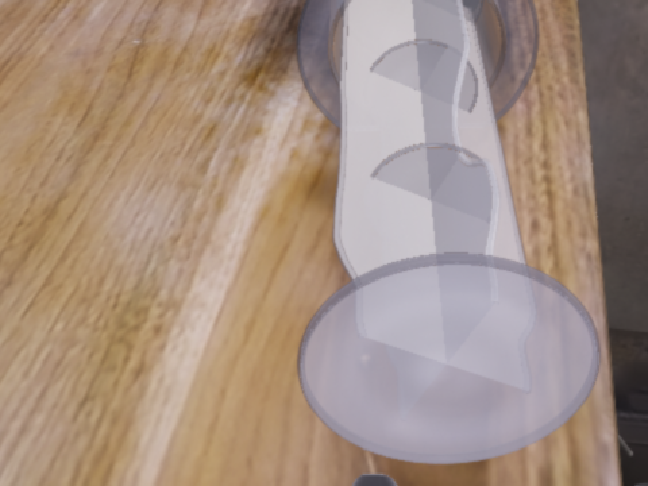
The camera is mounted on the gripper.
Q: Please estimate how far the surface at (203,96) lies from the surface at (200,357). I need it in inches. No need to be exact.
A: A straight line from the surface at (203,96) to the surface at (200,357) would be 5 in long.
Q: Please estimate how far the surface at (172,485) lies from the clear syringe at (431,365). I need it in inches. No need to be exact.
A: A straight line from the surface at (172,485) to the clear syringe at (431,365) would be 3 in long.
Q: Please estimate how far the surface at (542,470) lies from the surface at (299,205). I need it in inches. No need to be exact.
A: A straight line from the surface at (542,470) to the surface at (299,205) would be 5 in long.
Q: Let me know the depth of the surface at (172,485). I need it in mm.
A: From the viewpoint of this photo, the surface at (172,485) is 208 mm away.
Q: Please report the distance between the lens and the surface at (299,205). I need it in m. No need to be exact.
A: In this image, the depth of the surface at (299,205) is roughly 0.29 m.
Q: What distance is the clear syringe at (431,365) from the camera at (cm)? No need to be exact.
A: The camera is separated from the clear syringe at (431,365) by 15 cm.
